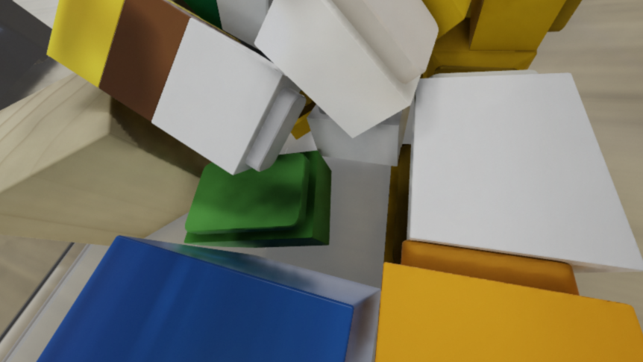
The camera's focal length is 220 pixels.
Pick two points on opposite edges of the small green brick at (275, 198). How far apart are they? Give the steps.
True span ≈ 5.0 cm
Opposite edges: (192, 202), (330, 197)
Span in the image = √((330 − 192)² + (202 − 197)²) = 138 px
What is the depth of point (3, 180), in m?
0.064
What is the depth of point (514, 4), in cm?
6.0
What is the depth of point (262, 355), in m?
0.031
